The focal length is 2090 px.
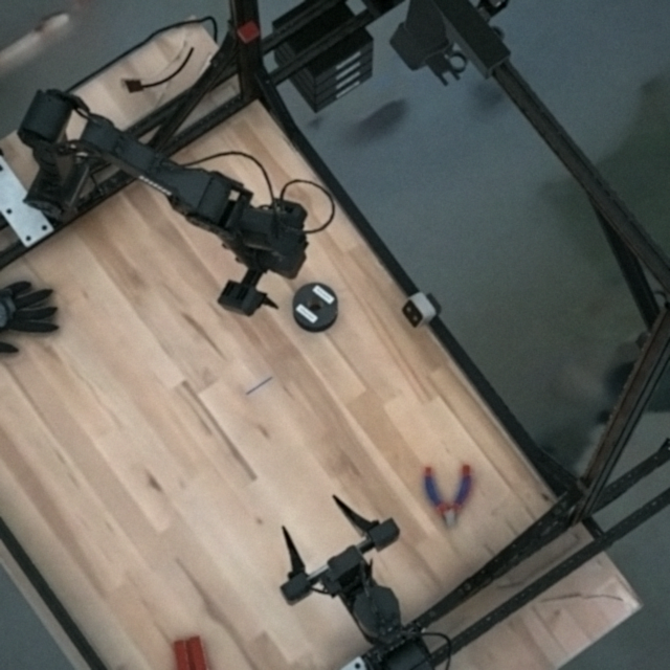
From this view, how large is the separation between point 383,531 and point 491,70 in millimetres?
927

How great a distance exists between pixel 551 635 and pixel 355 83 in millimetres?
999

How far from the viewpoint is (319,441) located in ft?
10.477

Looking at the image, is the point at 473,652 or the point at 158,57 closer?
the point at 473,652

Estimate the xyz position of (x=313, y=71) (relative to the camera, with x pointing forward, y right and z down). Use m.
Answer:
(3.374, -0.035, -0.425)

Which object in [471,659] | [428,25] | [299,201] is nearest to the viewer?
[428,25]

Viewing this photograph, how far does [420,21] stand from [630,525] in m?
1.164

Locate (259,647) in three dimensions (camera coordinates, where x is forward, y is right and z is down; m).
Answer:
(3.101, -0.113, 0.463)

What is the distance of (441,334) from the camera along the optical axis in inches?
126.86

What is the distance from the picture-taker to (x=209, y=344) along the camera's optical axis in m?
3.239

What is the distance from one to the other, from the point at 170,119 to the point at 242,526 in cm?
63.7

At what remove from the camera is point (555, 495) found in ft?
10.331

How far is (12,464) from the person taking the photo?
10.444 ft

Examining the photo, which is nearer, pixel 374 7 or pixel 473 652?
pixel 473 652

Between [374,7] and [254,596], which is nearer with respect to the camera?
[254,596]

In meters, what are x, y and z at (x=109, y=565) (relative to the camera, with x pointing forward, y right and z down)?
(3.137, -0.338, 0.346)

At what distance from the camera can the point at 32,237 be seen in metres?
3.263

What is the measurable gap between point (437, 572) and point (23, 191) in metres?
0.880

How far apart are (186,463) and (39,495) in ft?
0.749

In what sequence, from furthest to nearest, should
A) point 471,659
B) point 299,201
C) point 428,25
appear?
point 299,201, point 471,659, point 428,25

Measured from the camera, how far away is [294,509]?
316.2 centimetres

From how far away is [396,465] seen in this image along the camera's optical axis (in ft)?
10.440

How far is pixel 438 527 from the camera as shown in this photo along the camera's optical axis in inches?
124.17
